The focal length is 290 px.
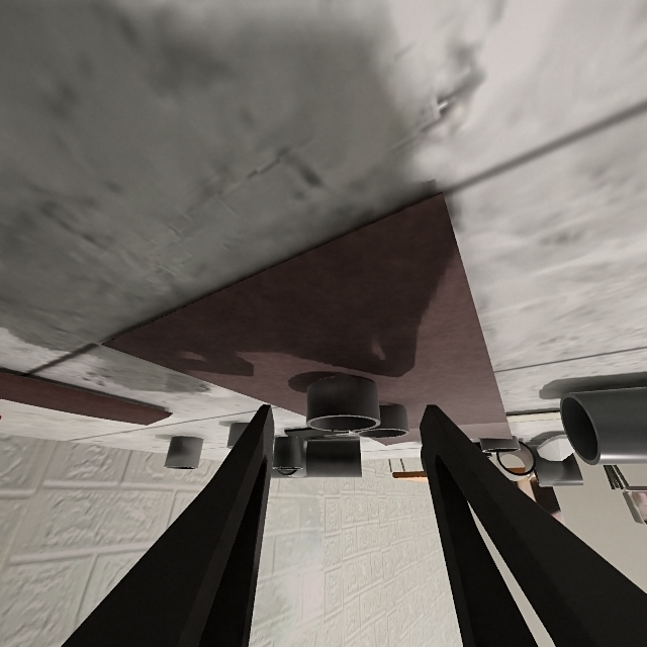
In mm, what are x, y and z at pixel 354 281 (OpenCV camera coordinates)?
(7, -9, 62)

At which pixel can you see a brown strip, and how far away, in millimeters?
[64,396], 127 millimeters

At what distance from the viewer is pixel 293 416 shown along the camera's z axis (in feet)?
0.574

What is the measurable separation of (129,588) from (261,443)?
0.040 m

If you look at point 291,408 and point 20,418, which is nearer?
point 291,408

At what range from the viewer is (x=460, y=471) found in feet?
0.247

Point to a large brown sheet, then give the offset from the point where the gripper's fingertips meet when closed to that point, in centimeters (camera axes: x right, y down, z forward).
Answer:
[288,328], offset (-1.8, -3.1, -2.3)

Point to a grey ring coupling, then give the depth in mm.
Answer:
[357, 398], 105 mm

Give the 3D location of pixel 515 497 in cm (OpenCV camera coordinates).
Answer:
(4.1, 3.7, 6.2)

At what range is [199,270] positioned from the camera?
62mm

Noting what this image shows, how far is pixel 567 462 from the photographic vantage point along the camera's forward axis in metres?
0.236

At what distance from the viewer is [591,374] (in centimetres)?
11.4

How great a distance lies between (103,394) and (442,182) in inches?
6.55

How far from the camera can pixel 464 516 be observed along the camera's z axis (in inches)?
3.32

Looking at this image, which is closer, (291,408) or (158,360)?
(158,360)

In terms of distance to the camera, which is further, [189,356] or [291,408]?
[291,408]

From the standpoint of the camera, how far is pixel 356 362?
0.327 feet

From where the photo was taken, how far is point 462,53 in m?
0.032

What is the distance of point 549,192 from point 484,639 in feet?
0.334

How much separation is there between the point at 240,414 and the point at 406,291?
14.2cm
